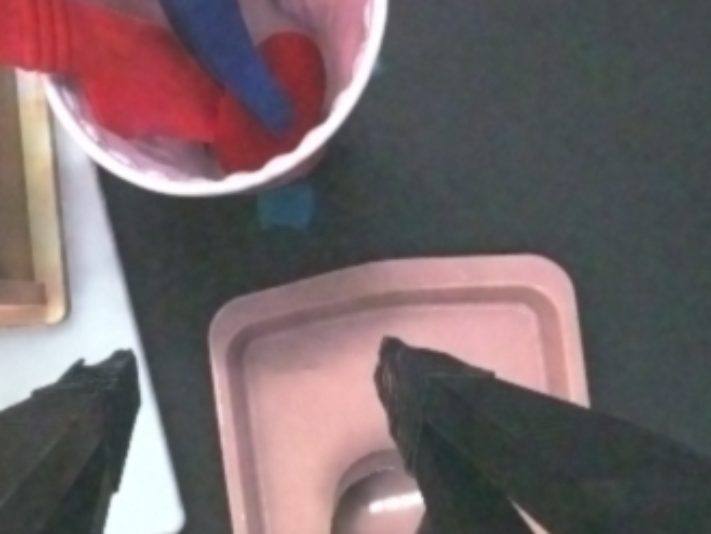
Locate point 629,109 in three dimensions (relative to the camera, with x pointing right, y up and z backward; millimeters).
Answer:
(105, 59, -300)

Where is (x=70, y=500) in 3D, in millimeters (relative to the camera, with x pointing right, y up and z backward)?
(-51, -41, -108)

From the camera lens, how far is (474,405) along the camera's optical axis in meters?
0.11

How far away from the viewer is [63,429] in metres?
0.09

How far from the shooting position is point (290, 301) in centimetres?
28.1

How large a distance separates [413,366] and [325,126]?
0.267 feet

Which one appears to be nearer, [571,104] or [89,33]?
[89,33]

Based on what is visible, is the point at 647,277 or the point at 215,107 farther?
the point at 647,277

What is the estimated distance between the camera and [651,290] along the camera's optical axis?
0.30 meters

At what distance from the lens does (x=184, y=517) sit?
0.28 meters

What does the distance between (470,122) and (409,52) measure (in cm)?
3.8

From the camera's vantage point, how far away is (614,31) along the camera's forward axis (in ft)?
0.99

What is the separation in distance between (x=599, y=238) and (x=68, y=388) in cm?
24.1

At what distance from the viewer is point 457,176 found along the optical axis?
0.977ft

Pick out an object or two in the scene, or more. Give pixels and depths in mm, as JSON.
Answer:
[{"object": "red handled utensil", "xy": [115, 57], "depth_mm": 205}, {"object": "blue handled utensil", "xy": [266, 126], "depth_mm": 263}]

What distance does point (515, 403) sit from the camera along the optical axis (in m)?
0.11

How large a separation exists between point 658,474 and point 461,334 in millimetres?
209
